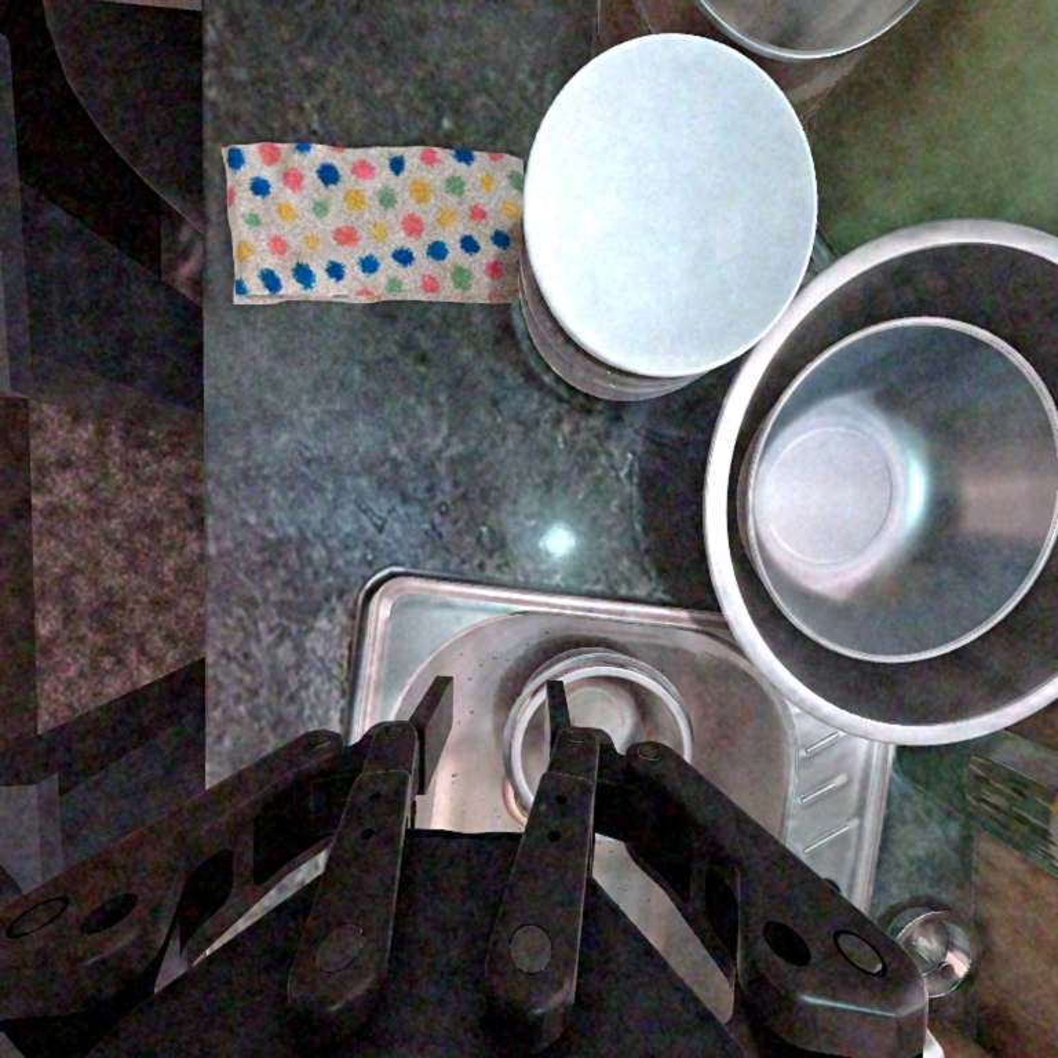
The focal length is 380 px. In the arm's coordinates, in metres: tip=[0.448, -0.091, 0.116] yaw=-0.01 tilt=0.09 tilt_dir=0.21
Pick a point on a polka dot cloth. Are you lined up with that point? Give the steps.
Polka dot cloth: pixel (458, 247)
Where the gripper would land: (500, 618)
Error right in the picture ~ -0.038 m
Error up in the picture ~ 0.258 m
Picture right, in the arm's axes = (cos(yaw), sin(yaw)) = (cos(-0.01), sin(-0.01)) = (1.000, -0.010)
Picture up, in the arm's axes = (-sin(yaw), cos(yaw)) = (0.010, 1.000)
Move = error right * picture right + error up * picture up = -0.038 * (1.000, -0.010) + 0.258 * (0.010, 1.000) = (-0.035, 0.258) m
Target = tip + move = (0.448, -0.091) + (-0.035, 0.258) = (0.413, 0.167) m
Length of the move = sqrt((-0.035)**2 + 0.258**2) = 0.260 m
Lined up (within 0.02 m)? 0.260 >= 0.02, so no
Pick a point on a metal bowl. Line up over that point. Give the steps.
Metal bowl: pixel (907, 528)
Where the gripper would land: (500, 618)
Error right in the picture ~ 0.303 m
Error up in the picture ~ 0.075 m
Picture right, in the arm's axes = (cos(yaw), sin(yaw)) = (cos(-0.01), sin(-0.01)) = (1.000, -0.010)
Picture up, in the arm's axes = (-sin(yaw), cos(yaw)) = (0.010, 1.000)
Move = error right * picture right + error up * picture up = 0.303 * (1.000, -0.010) + 0.075 * (0.010, 1.000) = (0.304, 0.072) m
Target = tip + move = (0.448, -0.091) + (0.304, 0.072) = (0.752, -0.019) m
Length of the move = sqrt(0.304**2 + 0.072**2) = 0.312 m
Lined up before moving (within 0.02 m)? 0.312 >= 0.02, so no
